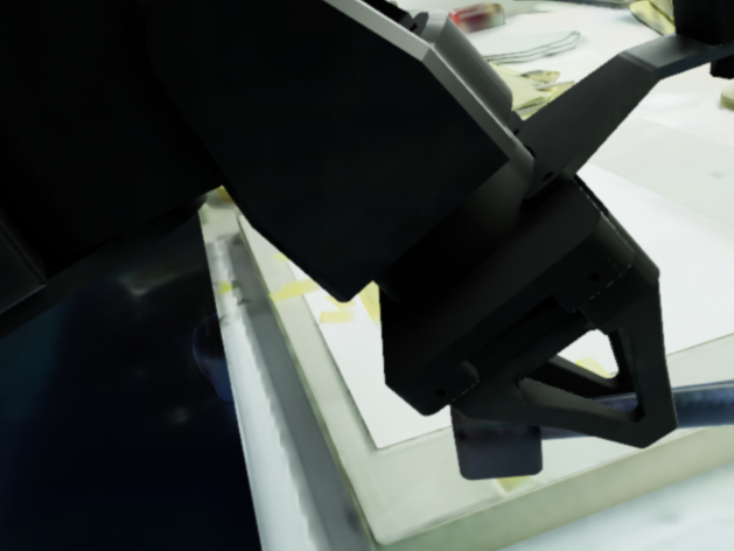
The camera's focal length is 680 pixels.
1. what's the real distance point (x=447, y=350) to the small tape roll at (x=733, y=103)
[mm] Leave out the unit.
693
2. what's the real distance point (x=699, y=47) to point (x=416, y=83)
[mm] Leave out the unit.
77
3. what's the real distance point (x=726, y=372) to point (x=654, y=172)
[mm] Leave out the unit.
264
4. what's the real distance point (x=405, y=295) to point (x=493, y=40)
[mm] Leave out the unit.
1134
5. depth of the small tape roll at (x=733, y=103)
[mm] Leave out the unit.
724
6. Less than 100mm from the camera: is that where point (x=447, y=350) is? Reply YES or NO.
NO
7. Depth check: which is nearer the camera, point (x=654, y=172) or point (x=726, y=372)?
point (x=726, y=372)
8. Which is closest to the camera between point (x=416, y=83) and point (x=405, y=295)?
point (x=416, y=83)
